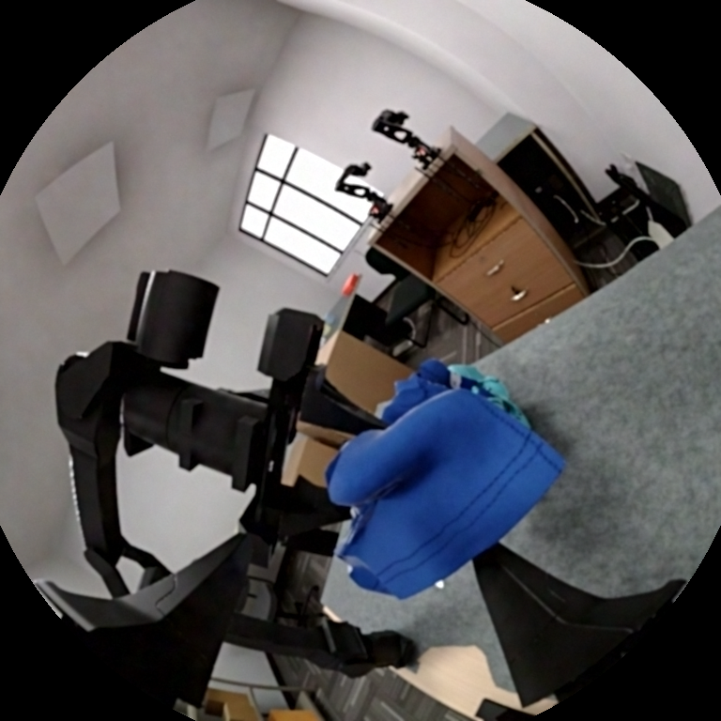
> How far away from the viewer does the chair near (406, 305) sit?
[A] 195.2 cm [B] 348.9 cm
A
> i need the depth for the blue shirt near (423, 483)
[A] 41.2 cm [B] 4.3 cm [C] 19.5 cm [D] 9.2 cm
D
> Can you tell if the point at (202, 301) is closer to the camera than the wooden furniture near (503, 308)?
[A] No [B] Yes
B
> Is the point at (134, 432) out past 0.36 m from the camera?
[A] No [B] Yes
A
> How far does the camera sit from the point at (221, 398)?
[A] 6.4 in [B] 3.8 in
A
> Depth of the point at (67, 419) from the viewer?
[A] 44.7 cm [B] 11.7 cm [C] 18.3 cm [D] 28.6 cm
B
